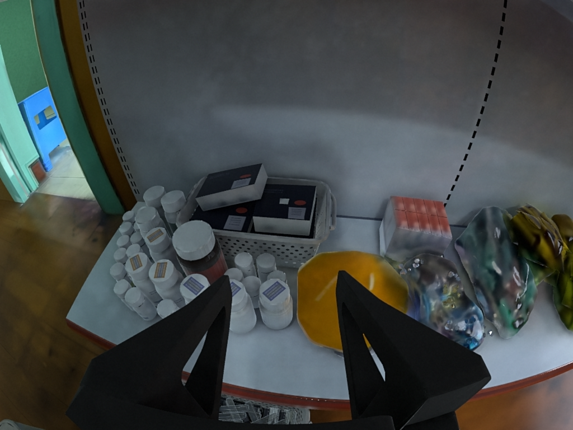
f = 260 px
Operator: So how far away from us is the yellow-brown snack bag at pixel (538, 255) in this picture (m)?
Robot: 0.297 m from the camera.
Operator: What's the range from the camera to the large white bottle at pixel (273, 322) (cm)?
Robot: I'd estimate 32.6 cm.
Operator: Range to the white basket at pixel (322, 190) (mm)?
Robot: 452 mm or so.
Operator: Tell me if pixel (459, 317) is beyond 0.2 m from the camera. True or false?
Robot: True.
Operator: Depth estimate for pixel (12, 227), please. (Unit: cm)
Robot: 74.7 cm, roughly.
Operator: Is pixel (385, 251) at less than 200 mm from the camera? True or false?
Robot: False.
